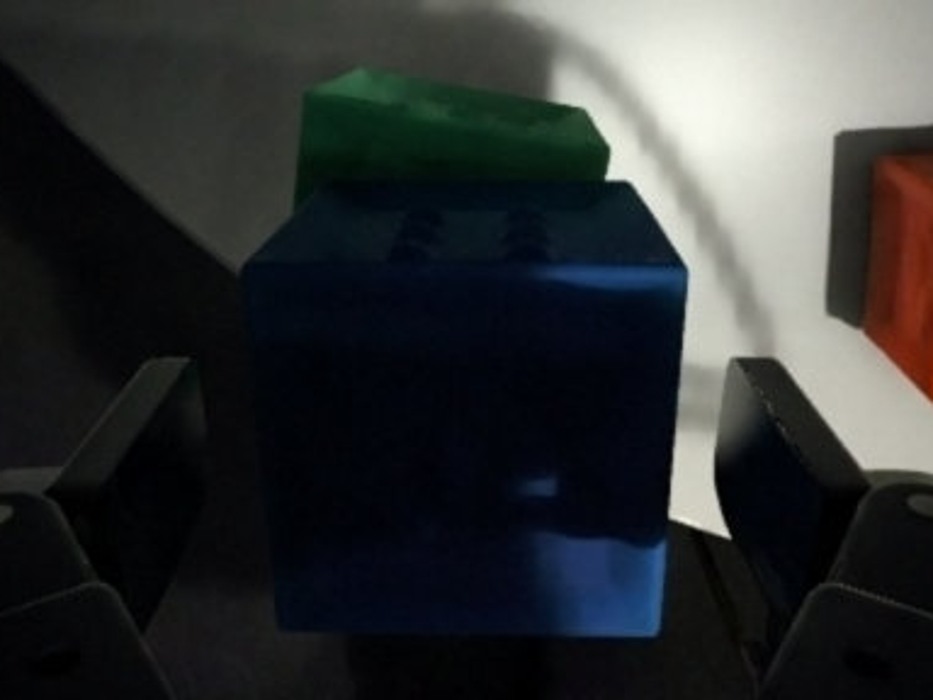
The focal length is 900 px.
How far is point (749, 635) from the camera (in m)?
1.267
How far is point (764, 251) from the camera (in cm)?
27.3
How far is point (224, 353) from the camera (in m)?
1.091
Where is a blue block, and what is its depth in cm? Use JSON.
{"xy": [411, 441], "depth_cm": 11.7}
